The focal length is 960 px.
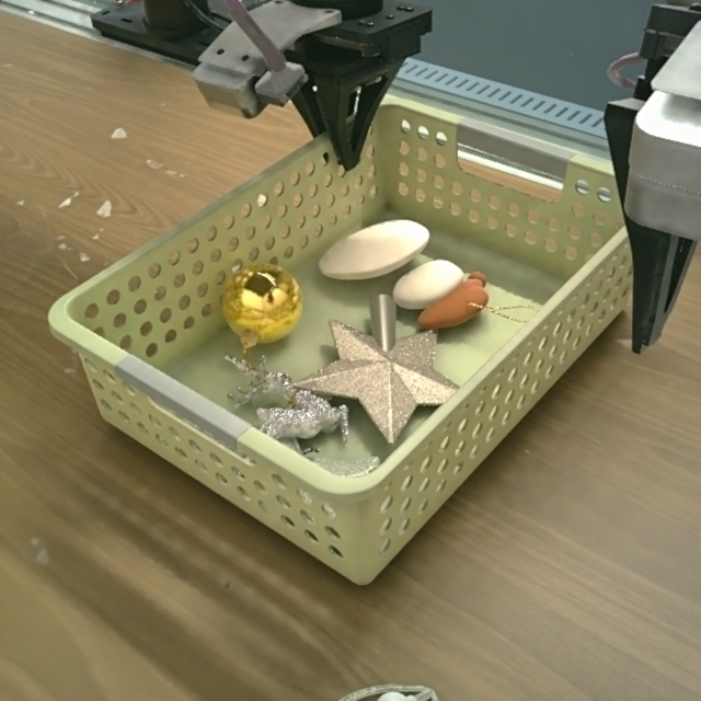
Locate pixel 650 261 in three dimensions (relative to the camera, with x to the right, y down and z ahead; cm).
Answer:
(8.6, -2.6, 27.8)

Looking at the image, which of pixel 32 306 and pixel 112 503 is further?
pixel 32 306

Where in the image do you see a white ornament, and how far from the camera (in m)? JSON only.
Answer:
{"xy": [441, 299], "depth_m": 0.591}

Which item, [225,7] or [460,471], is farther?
[225,7]

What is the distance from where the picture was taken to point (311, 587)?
46.0cm

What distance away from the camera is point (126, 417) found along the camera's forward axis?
1.795 feet

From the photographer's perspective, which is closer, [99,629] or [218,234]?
[99,629]

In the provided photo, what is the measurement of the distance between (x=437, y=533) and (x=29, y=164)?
0.50 m

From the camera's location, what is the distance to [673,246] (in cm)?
27.6

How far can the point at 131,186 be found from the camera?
2.472 feet

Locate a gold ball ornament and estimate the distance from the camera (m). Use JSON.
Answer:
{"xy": [252, 306], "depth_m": 0.560}

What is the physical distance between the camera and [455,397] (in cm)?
43.2

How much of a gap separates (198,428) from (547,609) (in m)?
0.20

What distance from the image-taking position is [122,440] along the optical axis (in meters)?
0.54

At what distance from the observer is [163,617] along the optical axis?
1.484 ft

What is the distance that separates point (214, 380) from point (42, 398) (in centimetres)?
10.4

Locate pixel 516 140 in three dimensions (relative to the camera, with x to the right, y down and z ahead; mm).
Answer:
(103, -131, 601)

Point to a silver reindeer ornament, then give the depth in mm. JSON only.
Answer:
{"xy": [318, 415], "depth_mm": 521}

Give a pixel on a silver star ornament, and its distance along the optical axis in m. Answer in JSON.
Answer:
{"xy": [393, 369], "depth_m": 0.541}

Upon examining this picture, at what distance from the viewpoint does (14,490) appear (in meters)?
0.52

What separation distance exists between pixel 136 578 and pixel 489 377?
197 millimetres
